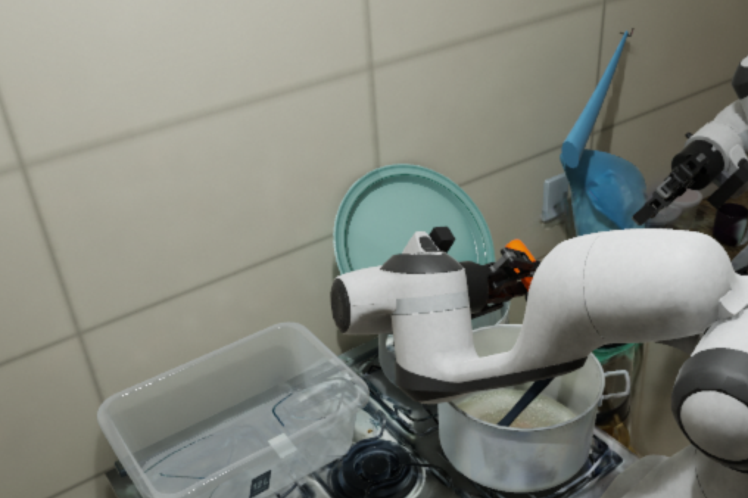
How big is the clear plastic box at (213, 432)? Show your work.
Real span ≈ 39.5 cm
Edges: (131, 477), (344, 362)
Span in the image = √((344 − 131)² + (477 − 362)²) = 242 px
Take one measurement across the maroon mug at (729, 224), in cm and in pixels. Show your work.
Real span ≈ 11.8 cm
Edges: (726, 245), (734, 203)
Span in the image = √((734 − 726)² + (245 − 203)²) = 43 px
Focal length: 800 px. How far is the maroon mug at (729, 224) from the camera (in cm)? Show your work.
Depth = focal length × real span / span in the image = 800 × 11.8 / 43 = 219.5 cm
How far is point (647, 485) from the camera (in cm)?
84.5
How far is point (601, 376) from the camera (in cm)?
131.3
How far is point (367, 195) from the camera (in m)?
1.536
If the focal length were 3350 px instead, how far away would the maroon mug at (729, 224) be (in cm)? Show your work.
Depth = focal length × real span / span in the image = 3350 × 11.8 / 43 = 919.3 cm
